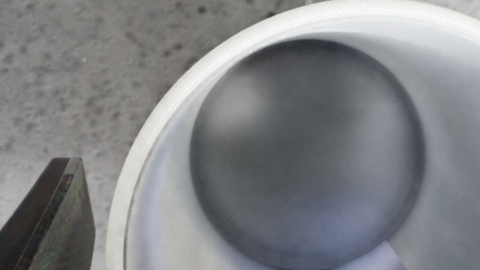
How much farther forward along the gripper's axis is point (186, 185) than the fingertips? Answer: Approximately 3.9 centimetres
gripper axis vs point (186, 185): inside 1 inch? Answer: No
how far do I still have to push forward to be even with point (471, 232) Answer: Approximately 1.5 centimetres
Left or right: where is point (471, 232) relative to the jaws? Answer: Right
